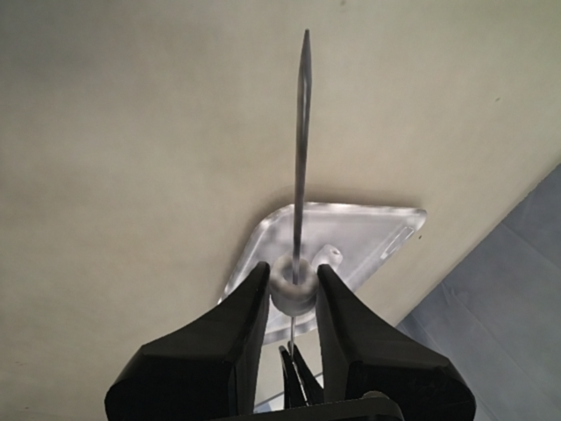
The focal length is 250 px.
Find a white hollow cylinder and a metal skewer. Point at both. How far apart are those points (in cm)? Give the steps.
White hollow cylinder: at (295, 306), depth ≈ 9.9 cm
Metal skewer: at (303, 74), depth ≈ 4.2 cm
Difference in the image plane ≈ 6.0 cm
Depth difference = 9.9 - 4.2 = 5.7 cm
Distance = √(difference in the image plane² + depth difference²) = √(6.0² + 5.7²) = 8.3 cm
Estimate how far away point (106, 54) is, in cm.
8.4
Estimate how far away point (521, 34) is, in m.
0.15
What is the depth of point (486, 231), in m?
0.43
